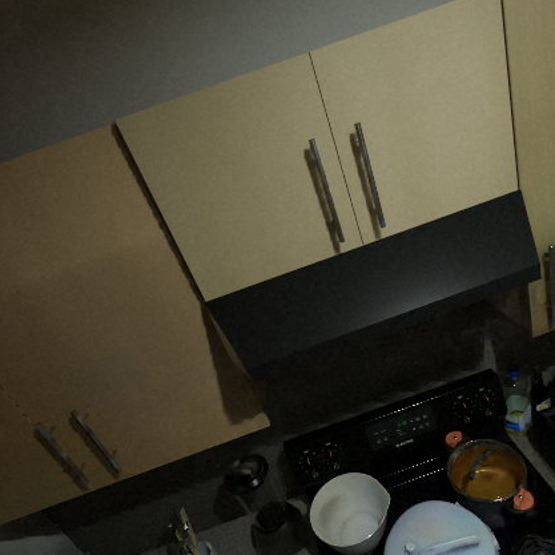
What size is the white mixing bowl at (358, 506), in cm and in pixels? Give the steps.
True size ≈ 24.9 cm
Opposite edges: (332, 548), (369, 475)
Size in the image = √((369 - 332)² + (548 - 475)²) = 82 px
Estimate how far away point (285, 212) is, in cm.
81.7
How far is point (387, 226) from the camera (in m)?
0.865
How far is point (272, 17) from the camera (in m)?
0.950
